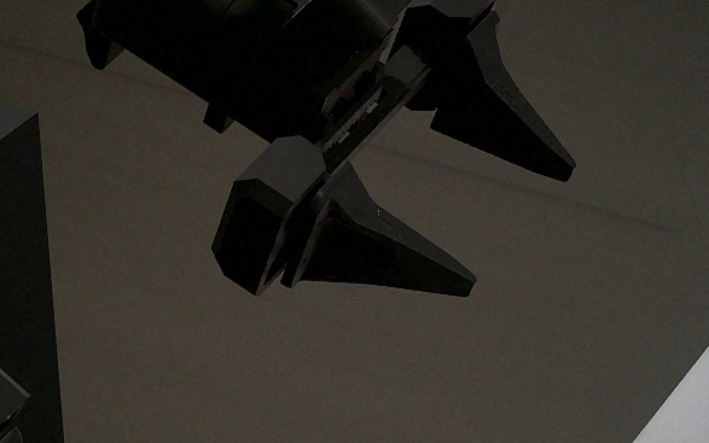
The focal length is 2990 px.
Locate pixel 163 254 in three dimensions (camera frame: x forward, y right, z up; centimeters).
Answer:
(290.5, -18.5, -3.2)

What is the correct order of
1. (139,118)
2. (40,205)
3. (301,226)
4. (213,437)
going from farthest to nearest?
(139,118)
(213,437)
(40,205)
(301,226)

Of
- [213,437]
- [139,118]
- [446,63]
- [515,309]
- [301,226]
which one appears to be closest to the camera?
[301,226]

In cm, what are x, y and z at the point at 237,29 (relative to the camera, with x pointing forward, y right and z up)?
(127.5, -5.0, 8.2)

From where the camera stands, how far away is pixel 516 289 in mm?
2842

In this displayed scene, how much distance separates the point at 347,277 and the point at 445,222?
168.6 centimetres

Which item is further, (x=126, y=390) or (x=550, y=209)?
(x=550, y=209)

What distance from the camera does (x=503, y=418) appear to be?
266.1 cm

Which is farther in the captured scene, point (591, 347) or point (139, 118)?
point (139, 118)

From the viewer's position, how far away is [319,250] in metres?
1.262

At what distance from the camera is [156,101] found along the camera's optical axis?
124.61 inches

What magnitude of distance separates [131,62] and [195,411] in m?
0.668

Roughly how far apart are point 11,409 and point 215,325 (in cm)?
176.3

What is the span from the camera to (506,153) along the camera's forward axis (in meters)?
1.326

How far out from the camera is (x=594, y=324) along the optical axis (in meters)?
2.789

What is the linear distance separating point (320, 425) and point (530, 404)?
19.0 cm

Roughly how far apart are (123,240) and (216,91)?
164.6cm

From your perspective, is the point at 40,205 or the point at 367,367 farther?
the point at 367,367

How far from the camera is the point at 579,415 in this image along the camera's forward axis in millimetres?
2662

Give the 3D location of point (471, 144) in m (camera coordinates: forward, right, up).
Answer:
(1.337, 0.052, 0.035)

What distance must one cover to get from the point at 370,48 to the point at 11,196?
399 mm

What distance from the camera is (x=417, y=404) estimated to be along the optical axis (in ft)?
8.793

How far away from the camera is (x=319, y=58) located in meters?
1.254
